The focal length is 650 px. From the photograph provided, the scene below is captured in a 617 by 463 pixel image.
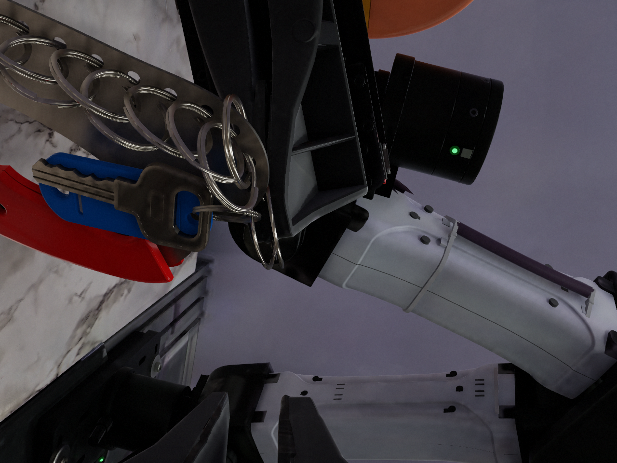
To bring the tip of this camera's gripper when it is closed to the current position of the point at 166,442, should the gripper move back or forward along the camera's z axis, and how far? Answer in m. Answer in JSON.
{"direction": "back", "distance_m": 0.034}

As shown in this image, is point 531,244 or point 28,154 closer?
point 28,154

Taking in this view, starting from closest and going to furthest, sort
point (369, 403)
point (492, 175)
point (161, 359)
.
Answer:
point (369, 403) < point (161, 359) < point (492, 175)

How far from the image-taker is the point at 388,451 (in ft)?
1.585

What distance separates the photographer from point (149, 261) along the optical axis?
0.203 metres

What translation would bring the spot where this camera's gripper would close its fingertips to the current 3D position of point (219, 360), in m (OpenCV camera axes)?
(-0.111, 0.141, 0.746)

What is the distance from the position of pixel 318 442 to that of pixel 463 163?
0.245 metres

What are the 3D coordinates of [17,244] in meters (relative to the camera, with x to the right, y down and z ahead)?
(-0.178, 0.008, 0.400)

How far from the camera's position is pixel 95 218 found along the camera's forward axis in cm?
18.0

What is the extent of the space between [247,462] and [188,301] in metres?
0.320

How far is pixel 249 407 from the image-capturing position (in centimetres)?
50.2

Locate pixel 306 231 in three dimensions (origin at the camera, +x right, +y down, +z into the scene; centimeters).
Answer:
(-0.1, 0.0, 37.3)

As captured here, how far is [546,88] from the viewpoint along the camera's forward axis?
0.752 m

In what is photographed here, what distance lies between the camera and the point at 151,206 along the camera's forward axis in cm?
17.1

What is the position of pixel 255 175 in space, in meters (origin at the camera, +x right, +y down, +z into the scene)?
(-0.014, -0.014, 0.168)

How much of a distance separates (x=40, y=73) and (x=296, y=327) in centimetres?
71.4

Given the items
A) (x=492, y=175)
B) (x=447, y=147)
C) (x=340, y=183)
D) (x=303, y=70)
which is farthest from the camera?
(x=492, y=175)

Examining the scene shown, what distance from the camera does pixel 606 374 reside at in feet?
1.309

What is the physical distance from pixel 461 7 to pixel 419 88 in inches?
5.17

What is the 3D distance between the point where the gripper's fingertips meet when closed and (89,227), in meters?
0.089

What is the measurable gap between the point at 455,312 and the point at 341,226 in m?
0.092

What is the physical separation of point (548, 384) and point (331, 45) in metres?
0.270

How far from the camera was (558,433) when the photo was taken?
40.4 centimetres

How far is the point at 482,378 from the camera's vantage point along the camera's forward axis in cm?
46.9

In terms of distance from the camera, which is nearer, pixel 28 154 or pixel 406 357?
pixel 28 154

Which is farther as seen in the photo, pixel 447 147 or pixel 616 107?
pixel 616 107

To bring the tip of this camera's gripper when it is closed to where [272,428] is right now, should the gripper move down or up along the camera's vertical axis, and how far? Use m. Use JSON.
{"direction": "down", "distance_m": 0.113}
